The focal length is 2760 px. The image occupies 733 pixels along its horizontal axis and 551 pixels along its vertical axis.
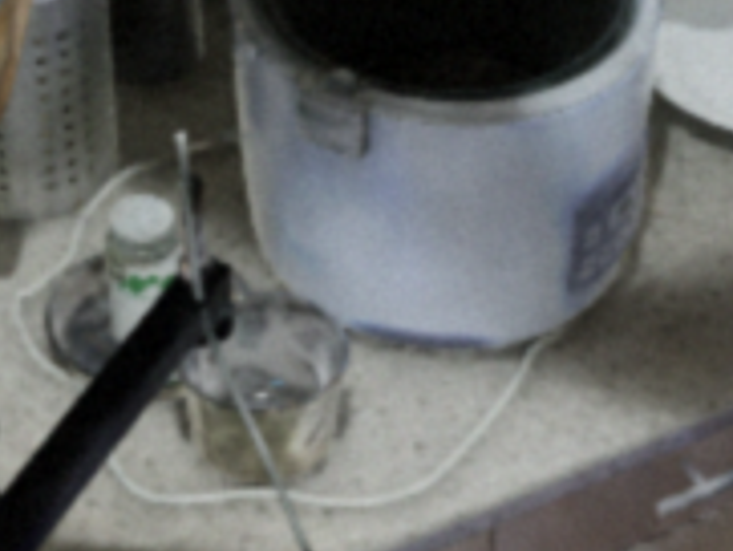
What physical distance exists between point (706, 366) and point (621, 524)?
5.50 inches

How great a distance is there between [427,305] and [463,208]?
88mm

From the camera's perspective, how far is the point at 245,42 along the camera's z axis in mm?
1677

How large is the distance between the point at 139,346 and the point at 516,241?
559mm

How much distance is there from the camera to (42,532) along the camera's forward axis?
112.3cm

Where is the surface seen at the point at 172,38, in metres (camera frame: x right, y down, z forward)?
(-0.137, -0.168, 1.962)

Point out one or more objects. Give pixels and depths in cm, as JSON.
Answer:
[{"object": "rice cooker", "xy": [415, 14], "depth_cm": 187.9}]

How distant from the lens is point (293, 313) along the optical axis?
5.637 feet

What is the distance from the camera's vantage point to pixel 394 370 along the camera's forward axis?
1.781 m

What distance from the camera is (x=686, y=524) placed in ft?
6.238

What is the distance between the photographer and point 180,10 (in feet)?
6.402

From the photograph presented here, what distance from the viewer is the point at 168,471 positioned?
171.5 centimetres

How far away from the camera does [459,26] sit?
1886 mm

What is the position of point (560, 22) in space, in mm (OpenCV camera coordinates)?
(130, -169, 1840)
